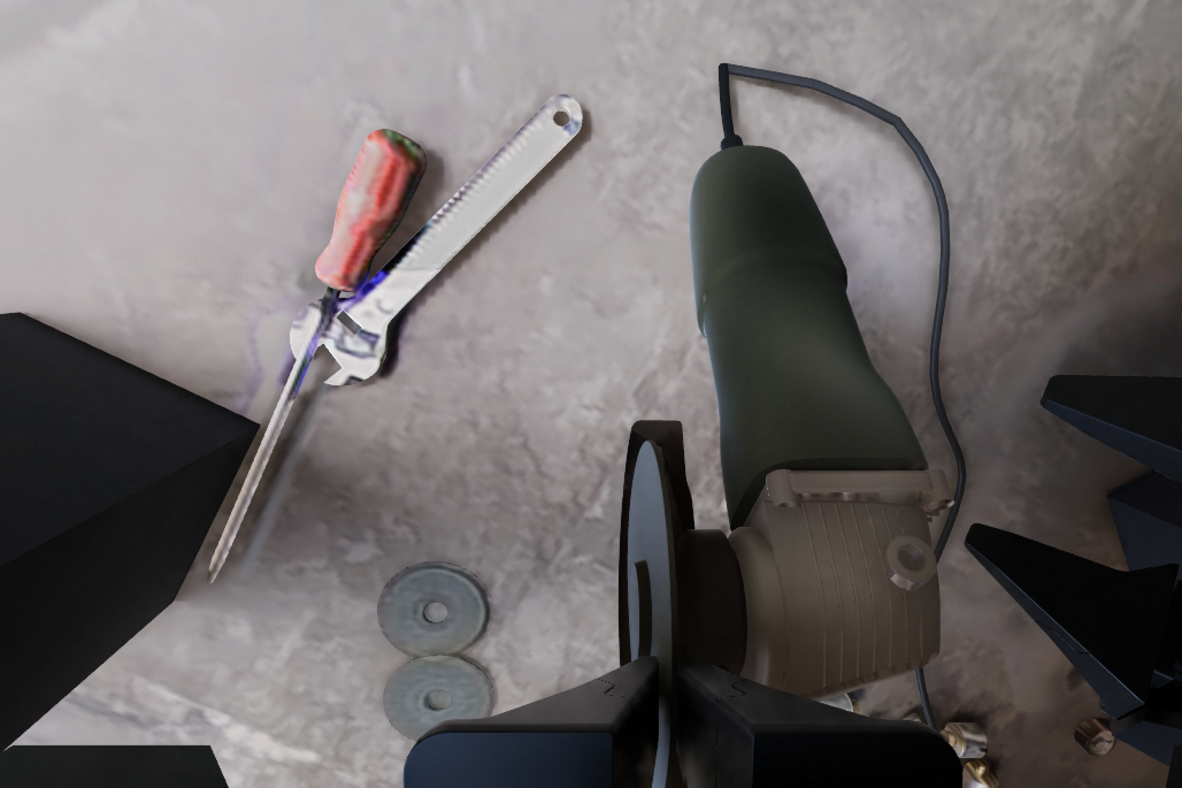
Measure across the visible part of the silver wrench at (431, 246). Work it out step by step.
True size ~ 20.7 cm
Edge pixels: (336, 360), (560, 94)
Size in pixels = sqrt((560 - 336)**2 + (360 - 94)**2) = 348 px
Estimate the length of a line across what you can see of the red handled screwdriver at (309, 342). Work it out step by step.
True size ~ 28.6 cm
Edge pixels: (211, 559), (404, 135)
Size in pixels = sqrt((404 - 211)**2 + (559 - 135)**2) = 466 px
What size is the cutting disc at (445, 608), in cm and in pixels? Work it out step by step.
True size ~ 7.9 cm
Edge pixels: (377, 612), (493, 606)
Size in pixels = sqrt((493 - 377)**2 + (612 - 606)**2) = 116 px
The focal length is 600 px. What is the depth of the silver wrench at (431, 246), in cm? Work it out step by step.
Distance from the camera = focal length * true size / size in pixels = 600 * 20.7 / 348 = 35.7 cm
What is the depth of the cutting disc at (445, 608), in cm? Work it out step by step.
Distance from the camera = focal length * true size / size in pixels = 600 * 7.9 / 116 = 40.9 cm
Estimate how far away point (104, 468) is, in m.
0.27
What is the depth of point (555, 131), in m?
0.35
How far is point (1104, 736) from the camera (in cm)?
51.5
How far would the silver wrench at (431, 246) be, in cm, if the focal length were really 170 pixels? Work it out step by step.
Distance from the camera = focal length * true size / size in pixels = 170 * 20.7 / 348 = 10.1 cm
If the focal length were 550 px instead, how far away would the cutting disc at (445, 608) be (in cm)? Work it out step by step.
Distance from the camera = focal length * true size / size in pixels = 550 * 7.9 / 116 = 37.5 cm
